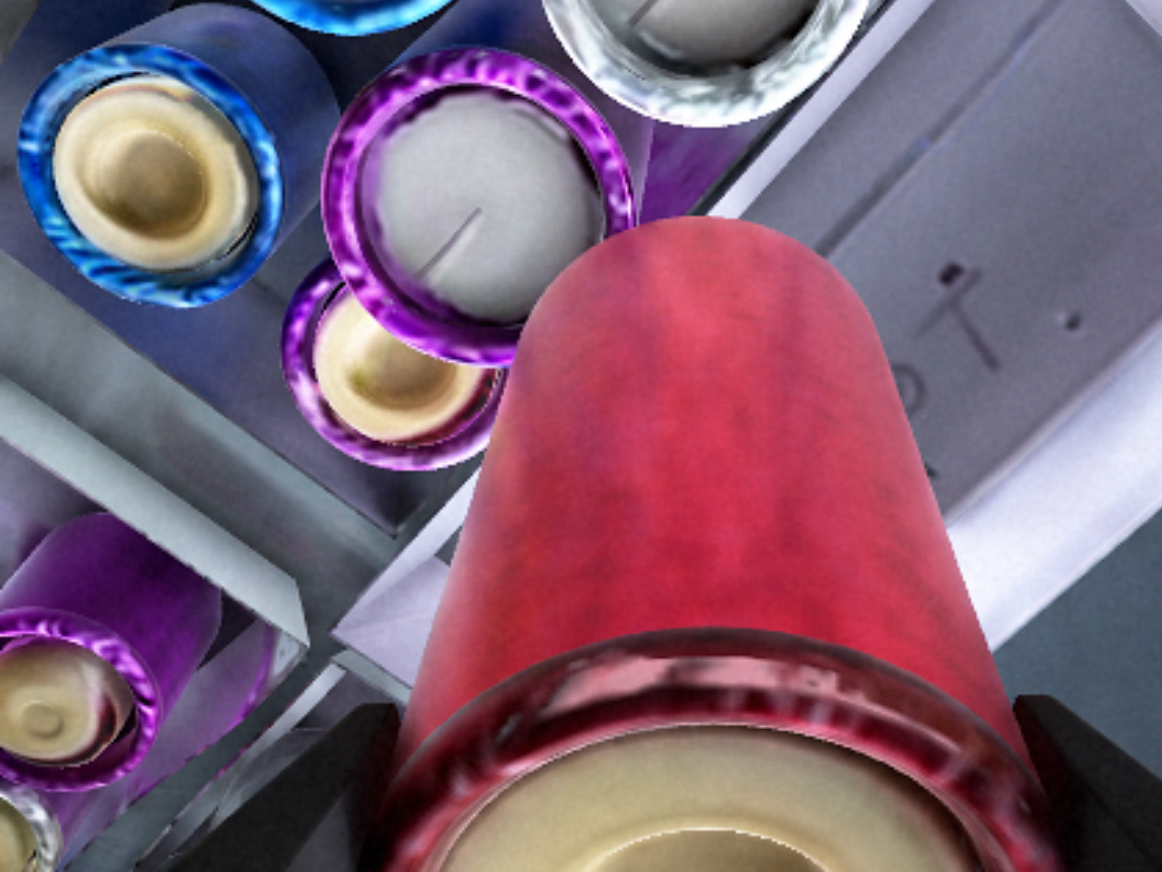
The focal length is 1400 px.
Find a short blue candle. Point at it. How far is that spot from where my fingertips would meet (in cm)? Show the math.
Where the fingertips would meet: at (707, 756), depth ≈ 11.5 cm
Short blue candle: at (139, 153), depth ≈ 27.9 cm
Forward = object depth − fingertip depth = 27.9 − 11.5 = 16.4 cm
Right of the fingertips ≈ -11.3 cm
Down from the fingertips ≈ -9.2 cm
Total distance = √(forward² + right² + down²) = √(16.4² + (-11.3)² + (-9.2)²) = 21.9 cm
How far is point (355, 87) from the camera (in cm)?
32.0
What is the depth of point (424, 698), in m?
0.104
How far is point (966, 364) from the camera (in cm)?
35.1
